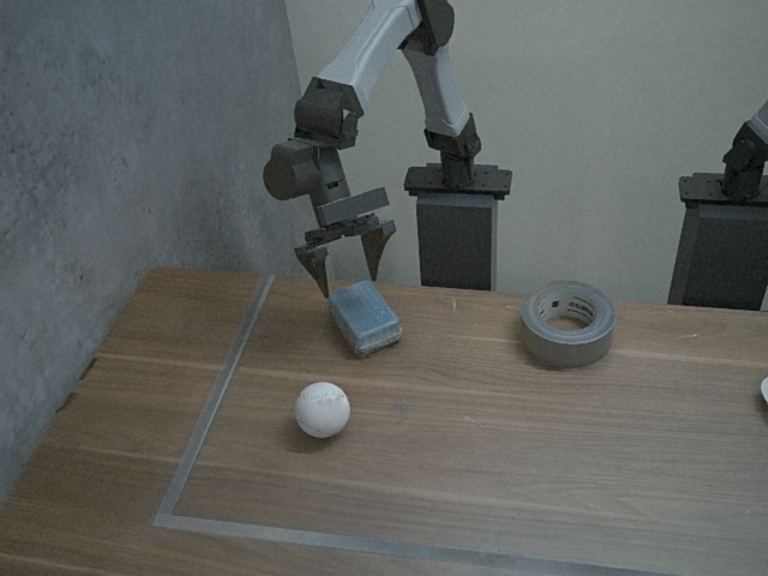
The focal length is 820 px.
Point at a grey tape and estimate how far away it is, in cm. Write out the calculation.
Pixel: (582, 297)
Edge pixels: (520, 317), (614, 330)
Span in pixels = sqrt((614 - 520)^2 + (330 - 317)^2) = 95 px
Real span: about 13.2 cm
Distance = focal length * real span / span in pixels = 820 * 13.2 / 95 = 113.9 cm
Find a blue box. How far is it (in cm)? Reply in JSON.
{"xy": [391, 340], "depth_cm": 123.2}
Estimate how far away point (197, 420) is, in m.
1.166
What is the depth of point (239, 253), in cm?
181.0
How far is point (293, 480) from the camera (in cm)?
107.6
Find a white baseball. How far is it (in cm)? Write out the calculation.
Pixel: (330, 403)
Edge pixels: (295, 410), (350, 410)
Span in pixels = 350 - 295 = 55 px
Real span: about 7.3 cm
Distance = focal length * real span / span in pixels = 820 * 7.3 / 55 = 108.8 cm
